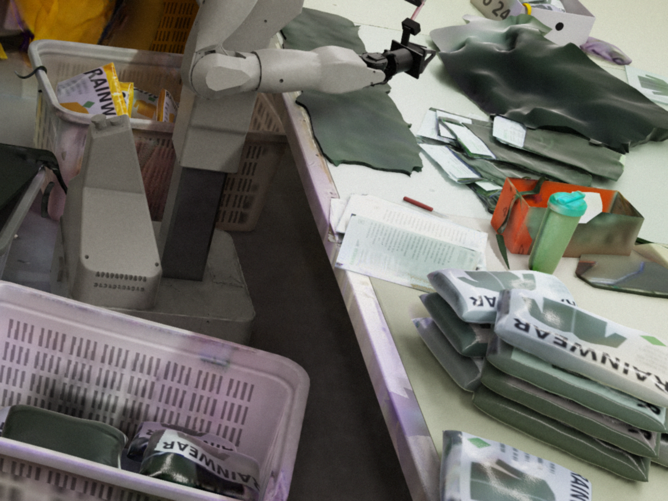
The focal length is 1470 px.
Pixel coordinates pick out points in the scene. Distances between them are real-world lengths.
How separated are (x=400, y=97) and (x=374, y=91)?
0.273ft

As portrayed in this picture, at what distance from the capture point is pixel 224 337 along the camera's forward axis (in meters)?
3.894

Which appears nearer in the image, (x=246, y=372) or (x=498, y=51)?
(x=246, y=372)

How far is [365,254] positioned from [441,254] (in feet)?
0.570

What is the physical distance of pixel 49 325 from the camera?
343.3cm

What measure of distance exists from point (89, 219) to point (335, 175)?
73.4 centimetres

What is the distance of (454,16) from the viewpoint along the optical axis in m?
4.705

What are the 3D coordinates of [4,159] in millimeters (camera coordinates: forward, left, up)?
(3904, 875, 242)

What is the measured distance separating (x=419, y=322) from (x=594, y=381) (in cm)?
40.3

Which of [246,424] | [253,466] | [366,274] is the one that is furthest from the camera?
[246,424]

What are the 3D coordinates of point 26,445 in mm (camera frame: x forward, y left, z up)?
(2932, 613, -390)

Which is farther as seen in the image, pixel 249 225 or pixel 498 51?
pixel 249 225

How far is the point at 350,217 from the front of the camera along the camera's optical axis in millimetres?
3165

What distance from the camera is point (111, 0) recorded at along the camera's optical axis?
18.265ft

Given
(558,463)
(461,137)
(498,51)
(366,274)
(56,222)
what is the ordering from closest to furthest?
(558,463) → (366,274) → (461,137) → (498,51) → (56,222)

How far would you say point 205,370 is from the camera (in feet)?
11.304

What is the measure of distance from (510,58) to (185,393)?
139.2 cm

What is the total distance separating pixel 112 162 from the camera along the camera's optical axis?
379.1 cm

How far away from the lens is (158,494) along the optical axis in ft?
9.630

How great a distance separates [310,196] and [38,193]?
165.7cm

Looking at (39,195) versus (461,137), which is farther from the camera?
(39,195)

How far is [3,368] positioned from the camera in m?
3.487

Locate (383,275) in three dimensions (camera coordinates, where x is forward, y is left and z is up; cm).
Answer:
(303.2, -10.2, -5.1)
